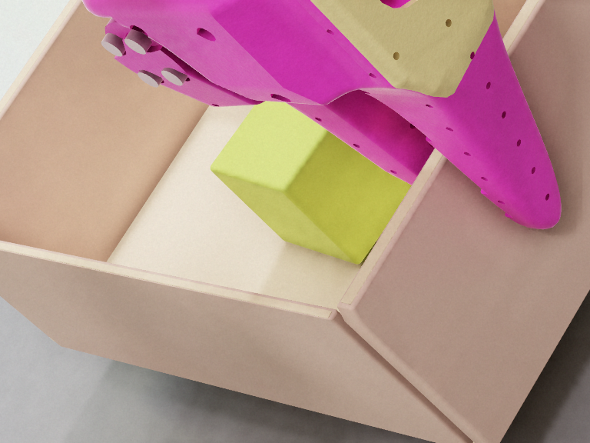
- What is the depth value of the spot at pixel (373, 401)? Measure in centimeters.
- About 53.9cm.
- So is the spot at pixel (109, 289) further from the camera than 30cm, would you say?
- Yep
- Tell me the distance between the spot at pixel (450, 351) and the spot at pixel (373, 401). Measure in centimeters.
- Approximately 2.9cm.
